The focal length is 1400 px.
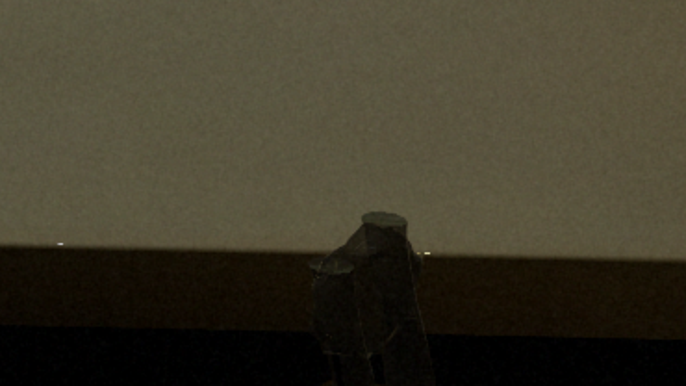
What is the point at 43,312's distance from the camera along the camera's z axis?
0.393m

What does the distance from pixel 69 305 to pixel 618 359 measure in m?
0.292

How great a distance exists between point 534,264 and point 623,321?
0.033 metres

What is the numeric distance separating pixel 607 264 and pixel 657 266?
0.014 metres

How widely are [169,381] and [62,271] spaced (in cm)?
23.9

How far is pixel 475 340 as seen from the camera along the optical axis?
1.966 feet

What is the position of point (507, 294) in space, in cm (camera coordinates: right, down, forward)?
(4.5, 2.8, 38.6)

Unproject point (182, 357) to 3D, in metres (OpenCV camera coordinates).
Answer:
(-0.069, 0.071, 0.607)

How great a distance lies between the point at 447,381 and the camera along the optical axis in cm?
61.3

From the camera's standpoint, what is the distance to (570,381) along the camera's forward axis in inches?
24.11

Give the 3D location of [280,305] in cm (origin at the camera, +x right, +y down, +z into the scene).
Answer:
(-1.7, 3.1, 39.0)

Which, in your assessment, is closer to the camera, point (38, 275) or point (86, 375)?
point (38, 275)

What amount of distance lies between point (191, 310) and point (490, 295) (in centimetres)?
8.3

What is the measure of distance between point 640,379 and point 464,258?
25.9cm

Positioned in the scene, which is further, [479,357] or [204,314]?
[479,357]

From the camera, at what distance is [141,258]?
38.1 cm

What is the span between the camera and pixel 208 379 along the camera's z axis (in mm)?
615

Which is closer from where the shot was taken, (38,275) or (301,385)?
(38,275)

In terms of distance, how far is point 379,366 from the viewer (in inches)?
23.97

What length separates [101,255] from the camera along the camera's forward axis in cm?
38.1

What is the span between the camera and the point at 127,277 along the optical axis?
0.385 m
